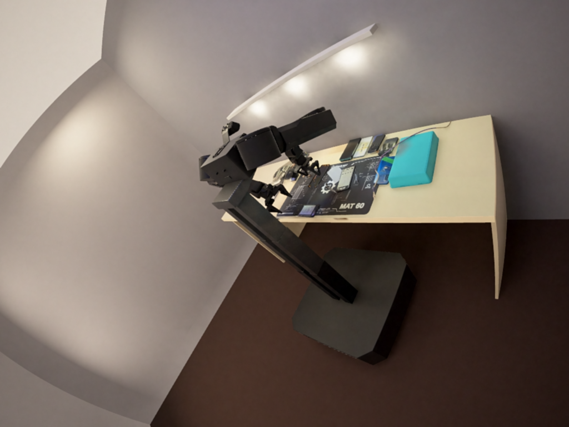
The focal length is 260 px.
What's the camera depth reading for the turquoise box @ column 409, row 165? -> 884 mm.
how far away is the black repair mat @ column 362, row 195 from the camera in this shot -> 1039 mm, roughly.
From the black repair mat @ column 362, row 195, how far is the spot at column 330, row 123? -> Close to 327 mm.
